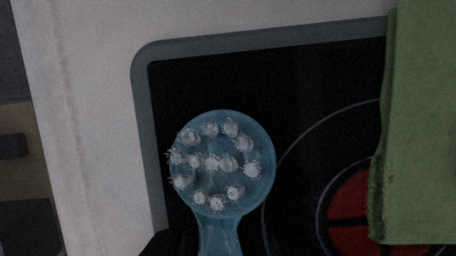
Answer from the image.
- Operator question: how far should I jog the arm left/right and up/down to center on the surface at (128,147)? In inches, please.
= left by 1.7; up by 1.6
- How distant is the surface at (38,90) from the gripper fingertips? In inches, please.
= 4.2
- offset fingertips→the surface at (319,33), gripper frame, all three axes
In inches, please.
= right by 1.4; up by 3.4; forward by 0.4
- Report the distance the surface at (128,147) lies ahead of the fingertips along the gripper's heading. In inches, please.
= 0.7
